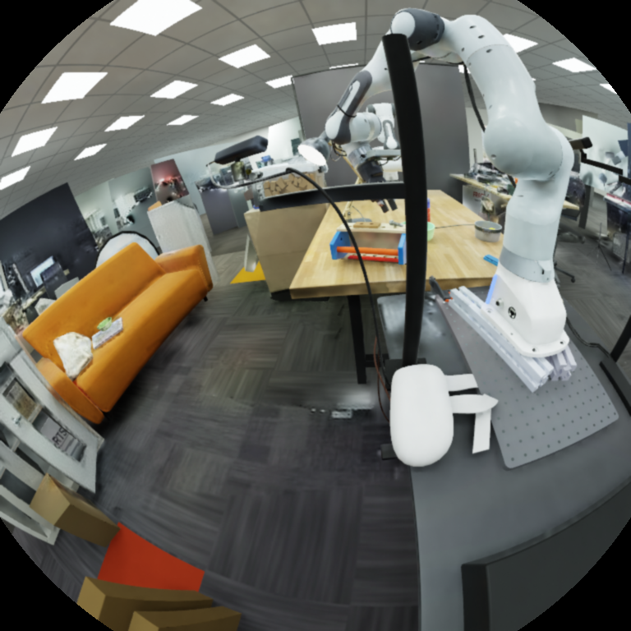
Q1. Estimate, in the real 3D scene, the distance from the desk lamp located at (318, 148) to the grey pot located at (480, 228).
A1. The distance from the desk lamp located at (318, 148) to the grey pot located at (480, 228) is 76.0 cm.

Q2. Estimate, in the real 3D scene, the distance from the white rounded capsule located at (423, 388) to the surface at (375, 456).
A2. The distance from the white rounded capsule located at (423, 388) to the surface at (375, 456) is 87.6 cm.

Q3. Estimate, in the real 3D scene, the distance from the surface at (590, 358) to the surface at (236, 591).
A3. The distance from the surface at (590, 358) to the surface at (236, 591) is 139.8 cm.

